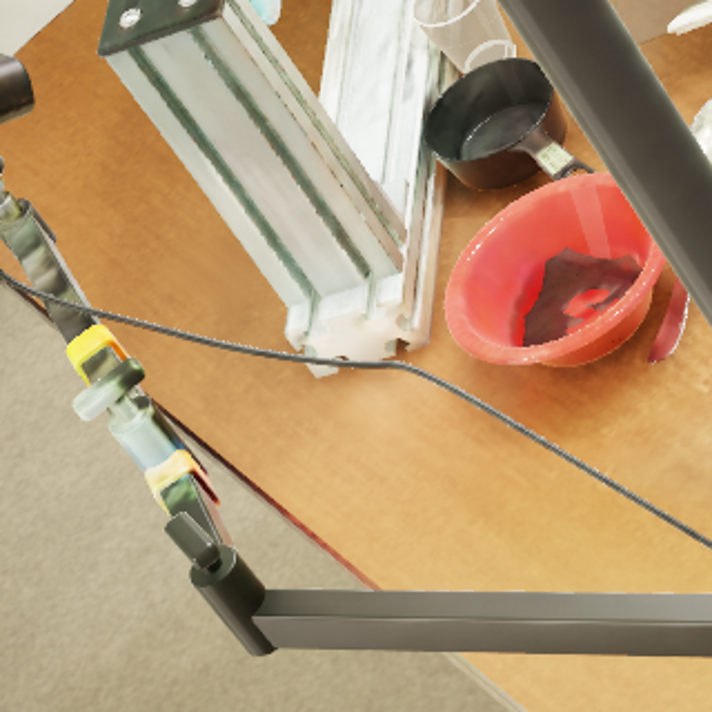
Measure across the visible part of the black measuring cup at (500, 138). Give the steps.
True span ≈ 8.1 cm
Endpoints: (446, 166), (562, 107)
Span in pixels = √((562 - 446)² + (166 - 107)²) = 130 px
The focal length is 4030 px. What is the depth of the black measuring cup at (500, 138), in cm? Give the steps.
Depth = focal length · true span / span in pixels = 4030 · 8.1 / 130 = 251.1 cm
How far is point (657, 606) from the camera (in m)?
1.762
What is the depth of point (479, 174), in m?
2.497
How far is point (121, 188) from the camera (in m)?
2.695
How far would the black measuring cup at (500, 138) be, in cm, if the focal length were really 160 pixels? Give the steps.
Depth = focal length · true span / span in pixels = 160 · 8.1 / 130 = 10.0 cm
